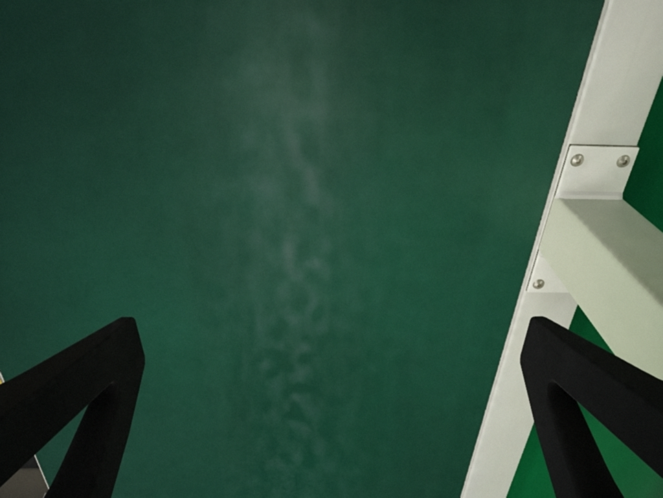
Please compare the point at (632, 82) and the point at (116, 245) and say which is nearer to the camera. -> the point at (632, 82)
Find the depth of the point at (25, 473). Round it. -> ~105 centimeters
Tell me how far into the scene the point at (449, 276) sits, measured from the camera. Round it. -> ~33 centimeters
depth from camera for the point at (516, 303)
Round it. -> ~34 centimeters
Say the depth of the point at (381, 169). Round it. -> ~28 centimeters
